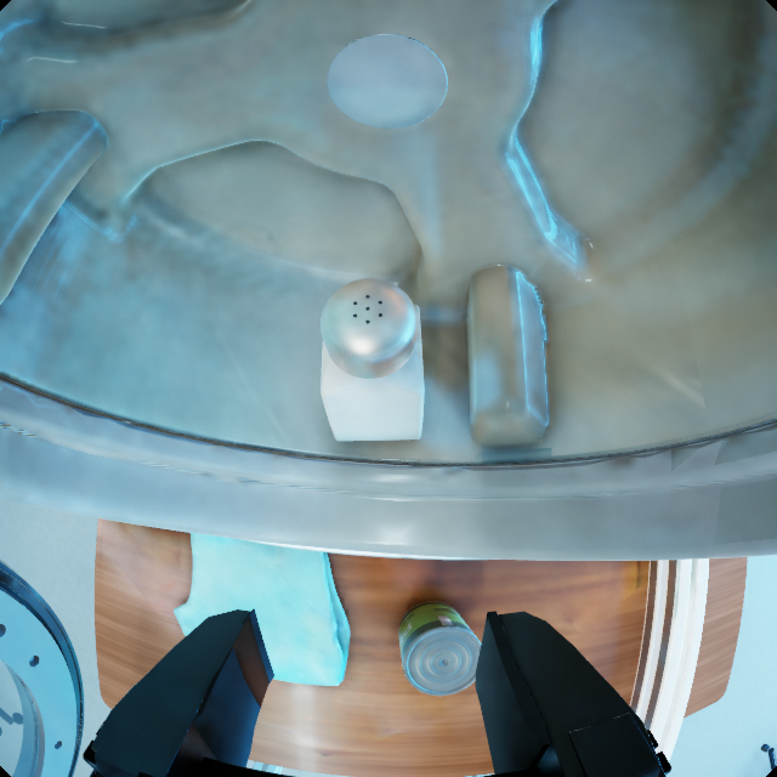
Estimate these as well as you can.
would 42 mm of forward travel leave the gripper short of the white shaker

No

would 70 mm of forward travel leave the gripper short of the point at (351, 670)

Yes

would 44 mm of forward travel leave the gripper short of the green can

Yes

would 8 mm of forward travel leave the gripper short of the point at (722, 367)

Yes

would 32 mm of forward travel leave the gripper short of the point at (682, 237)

Yes

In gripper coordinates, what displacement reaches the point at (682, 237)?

Go 112 mm to the right, 111 mm up and 43 mm forward.

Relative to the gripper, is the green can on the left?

No

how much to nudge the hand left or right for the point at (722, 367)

About 108 mm to the right, I think.

